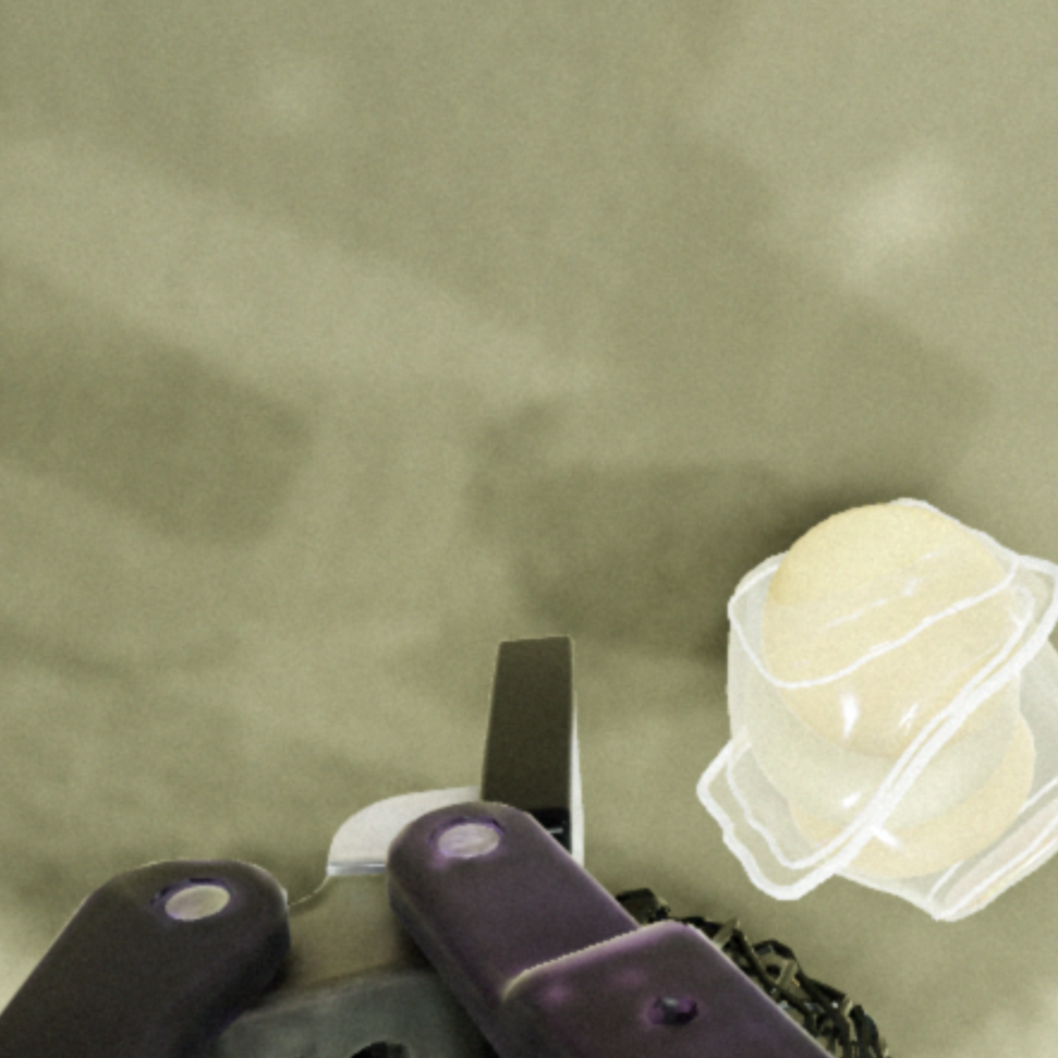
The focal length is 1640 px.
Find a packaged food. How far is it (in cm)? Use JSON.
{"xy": [901, 695], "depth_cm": 15.1}
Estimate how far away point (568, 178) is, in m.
0.156
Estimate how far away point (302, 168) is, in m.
0.155
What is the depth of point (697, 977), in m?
0.093
